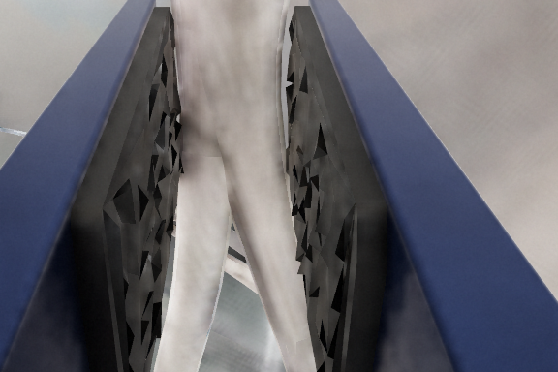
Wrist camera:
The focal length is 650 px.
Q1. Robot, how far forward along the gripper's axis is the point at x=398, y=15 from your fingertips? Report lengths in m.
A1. About 0.077 metres.

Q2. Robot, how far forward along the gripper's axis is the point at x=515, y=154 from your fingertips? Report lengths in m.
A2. About 0.076 metres.

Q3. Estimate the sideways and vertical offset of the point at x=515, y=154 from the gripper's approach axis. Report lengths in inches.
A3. Right 3.1 inches, down 2.0 inches.

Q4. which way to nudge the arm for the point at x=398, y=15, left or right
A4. Right.

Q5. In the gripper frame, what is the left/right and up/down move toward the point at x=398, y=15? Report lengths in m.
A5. Right 0.042 metres, down 0.011 metres.

